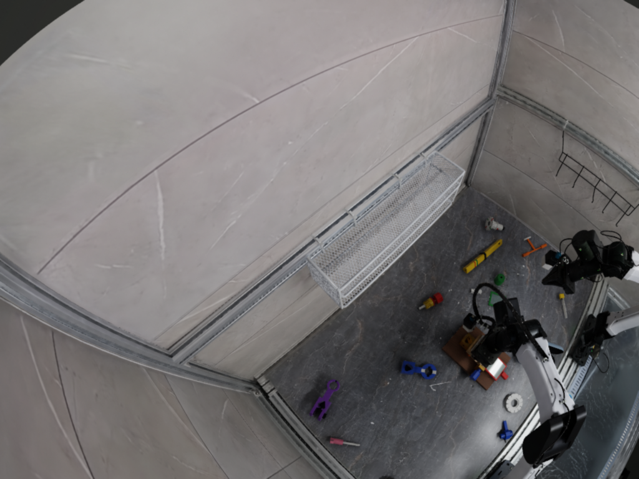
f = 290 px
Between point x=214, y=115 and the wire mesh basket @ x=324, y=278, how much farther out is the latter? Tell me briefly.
I'd say 255 millimetres.
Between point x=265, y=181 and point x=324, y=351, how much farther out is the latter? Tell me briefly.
I'd say 446 millimetres.
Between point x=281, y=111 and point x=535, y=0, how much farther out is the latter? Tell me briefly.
I'd say 104 millimetres.
